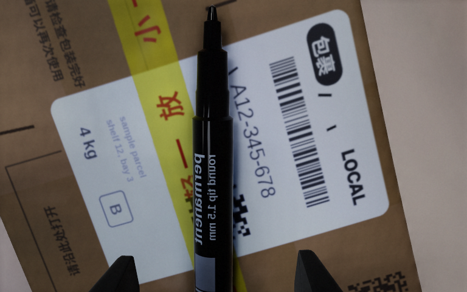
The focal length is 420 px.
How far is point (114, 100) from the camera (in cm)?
14.9
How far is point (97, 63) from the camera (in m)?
0.15
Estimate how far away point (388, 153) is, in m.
0.16
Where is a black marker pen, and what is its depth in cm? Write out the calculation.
Position in the image: (207, 146)
Opposite edges: (192, 148), (233, 148)
Span in pixels = 233 − 192 = 41 px
True span ≈ 1.4 cm
Distance = focal length × true span / span in pixels = 420 × 1.4 / 41 = 14.3 cm
